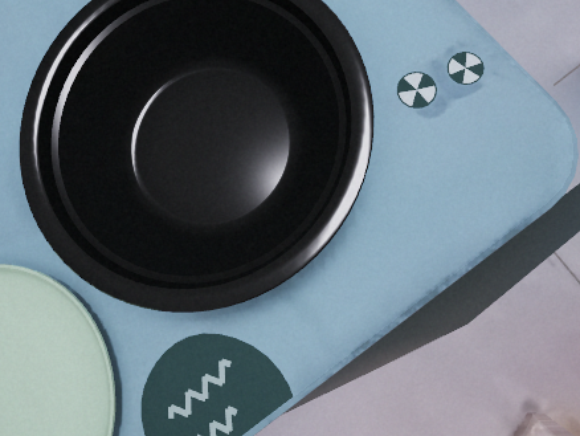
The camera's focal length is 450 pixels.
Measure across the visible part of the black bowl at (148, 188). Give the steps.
Actual size ~ 15.9 cm
Edge pixels: (19, 135), (373, 135)
Size in pixels = 373 - 19 = 354 px
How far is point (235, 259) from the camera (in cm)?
20.0
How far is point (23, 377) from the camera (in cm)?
23.0
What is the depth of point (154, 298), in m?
0.184
